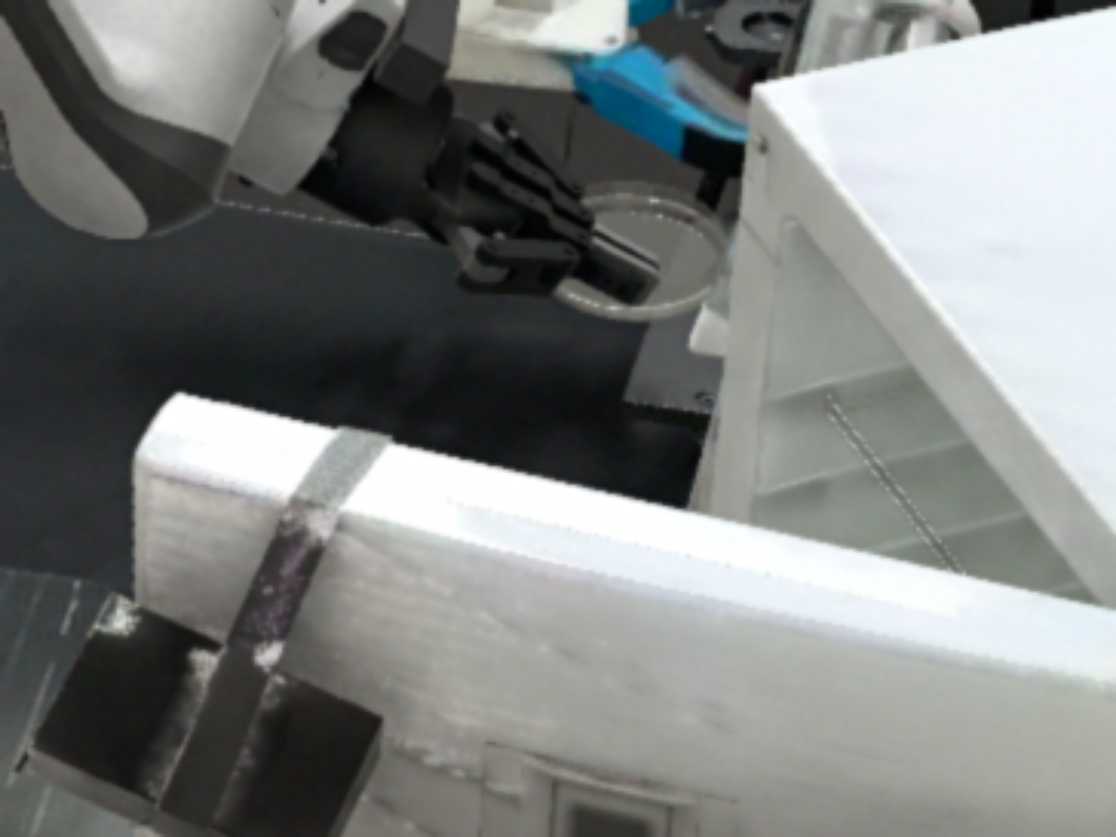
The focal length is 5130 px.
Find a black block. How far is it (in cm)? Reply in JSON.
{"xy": [105, 700], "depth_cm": 162.6}
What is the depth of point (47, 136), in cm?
217.1
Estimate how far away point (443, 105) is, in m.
2.35
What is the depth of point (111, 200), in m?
2.19
